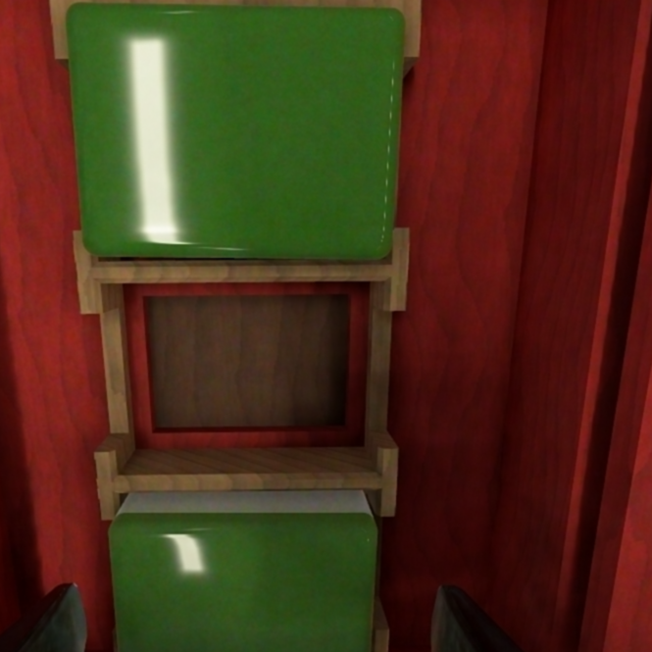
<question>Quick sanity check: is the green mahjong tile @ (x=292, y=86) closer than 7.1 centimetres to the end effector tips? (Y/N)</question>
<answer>N</answer>
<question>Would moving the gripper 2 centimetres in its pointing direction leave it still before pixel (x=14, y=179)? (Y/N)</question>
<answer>Y</answer>
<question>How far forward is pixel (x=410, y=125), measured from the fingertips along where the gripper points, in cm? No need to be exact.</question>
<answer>5 centimetres</answer>
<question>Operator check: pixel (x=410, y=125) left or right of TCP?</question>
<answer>Right</answer>
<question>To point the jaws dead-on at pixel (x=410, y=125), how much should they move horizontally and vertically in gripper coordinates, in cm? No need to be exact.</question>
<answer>3 centimetres right, 8 centimetres up</answer>
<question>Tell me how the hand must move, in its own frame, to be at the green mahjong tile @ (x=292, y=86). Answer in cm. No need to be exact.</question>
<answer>1 centimetre right, 9 centimetres up, 2 centimetres forward</answer>
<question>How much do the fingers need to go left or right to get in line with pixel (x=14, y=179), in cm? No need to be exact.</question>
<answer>5 centimetres left</answer>
